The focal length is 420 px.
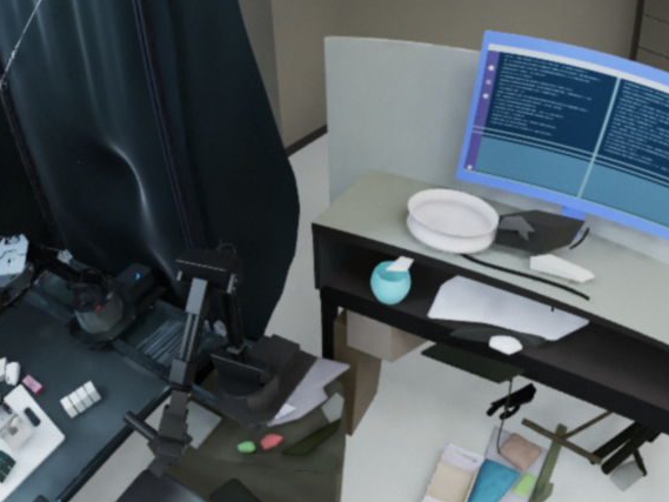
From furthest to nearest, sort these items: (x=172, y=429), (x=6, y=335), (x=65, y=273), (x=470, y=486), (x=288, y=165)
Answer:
(x=470, y=486)
(x=6, y=335)
(x=65, y=273)
(x=288, y=165)
(x=172, y=429)

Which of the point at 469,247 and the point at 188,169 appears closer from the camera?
the point at 188,169

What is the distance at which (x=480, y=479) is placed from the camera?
1.325 m

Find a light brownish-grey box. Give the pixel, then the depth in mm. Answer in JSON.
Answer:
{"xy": [389, 341], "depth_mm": 1170}

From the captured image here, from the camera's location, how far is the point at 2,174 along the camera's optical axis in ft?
3.310

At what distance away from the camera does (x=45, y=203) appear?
115.8 cm

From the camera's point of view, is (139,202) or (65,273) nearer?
(65,273)

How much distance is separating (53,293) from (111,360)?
0.446 metres

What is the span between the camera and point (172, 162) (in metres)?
0.735

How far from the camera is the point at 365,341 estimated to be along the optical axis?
4.003ft

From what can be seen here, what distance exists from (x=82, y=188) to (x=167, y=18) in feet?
2.093

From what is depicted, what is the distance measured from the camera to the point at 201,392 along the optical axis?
84.7 cm

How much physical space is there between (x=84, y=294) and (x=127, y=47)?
0.637m

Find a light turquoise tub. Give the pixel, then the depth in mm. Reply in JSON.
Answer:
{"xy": [389, 292], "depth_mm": 1061}

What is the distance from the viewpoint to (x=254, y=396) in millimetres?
758

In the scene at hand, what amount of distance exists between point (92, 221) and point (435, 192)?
973mm

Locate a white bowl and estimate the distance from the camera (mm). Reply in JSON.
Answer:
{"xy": [437, 216], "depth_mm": 1060}

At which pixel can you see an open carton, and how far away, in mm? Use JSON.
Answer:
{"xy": [448, 473], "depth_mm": 1422}

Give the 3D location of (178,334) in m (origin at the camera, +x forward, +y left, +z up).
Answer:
(1.010, 0.402, -0.209)

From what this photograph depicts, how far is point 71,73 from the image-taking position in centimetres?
78.2

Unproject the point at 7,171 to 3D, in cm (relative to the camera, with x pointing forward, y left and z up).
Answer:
(102.2, 100.6, 29.6)
